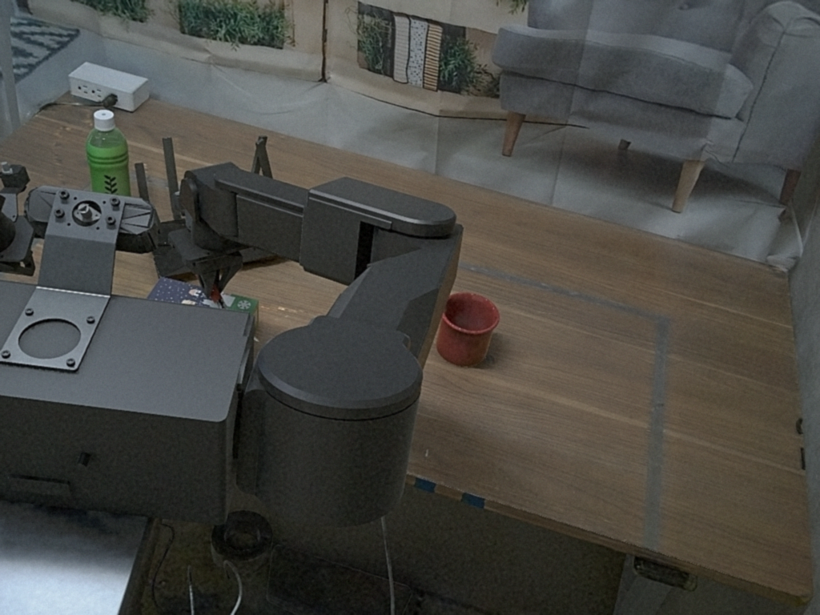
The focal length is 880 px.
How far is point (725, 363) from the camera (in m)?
1.458
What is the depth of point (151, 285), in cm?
140.6
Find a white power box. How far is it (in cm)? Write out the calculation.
Pixel: (132, 86)
Opposite edges: (68, 75), (147, 98)
Apparent span = √((147 - 68)² + (98 - 75)²) = 82 px
Physical span ≈ 15.7 cm
Depth = focal length × physical span / apparent span = 880 × 15.7 / 82 = 168.5 cm
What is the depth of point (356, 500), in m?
0.621
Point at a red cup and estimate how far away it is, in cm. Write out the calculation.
Pixel: (454, 338)
Opposite edges: (454, 364), (478, 295)
Apparent span = √((478 - 454)² + (364 - 295)²) = 73 px
Physical span ≈ 11.4 cm
Depth = focal length × physical span / apparent span = 880 × 11.4 / 73 = 137.4 cm
